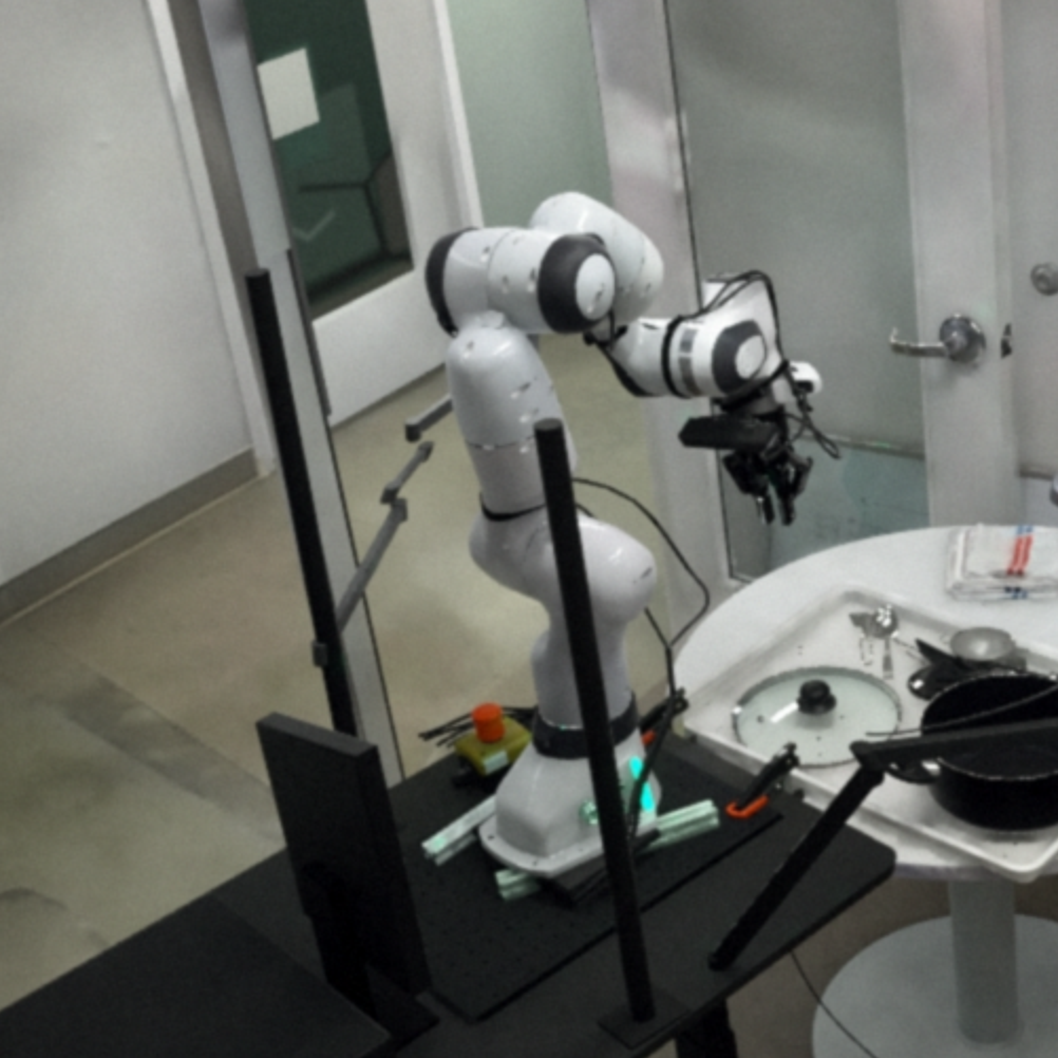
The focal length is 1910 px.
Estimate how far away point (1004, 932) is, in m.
3.021
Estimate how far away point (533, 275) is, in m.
1.985
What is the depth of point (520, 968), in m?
2.098
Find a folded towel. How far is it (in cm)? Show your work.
Location: (978, 552)
Opposite edges: (950, 556), (1057, 556)
Span in pixels = 1057 − 950 = 107 px
Real span ≈ 17.2 cm
Depth = focal length × real span ÷ span in pixels = 1910 × 17.2 ÷ 107 = 307.0 cm
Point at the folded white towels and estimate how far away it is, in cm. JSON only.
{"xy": [999, 594], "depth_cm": 303.2}
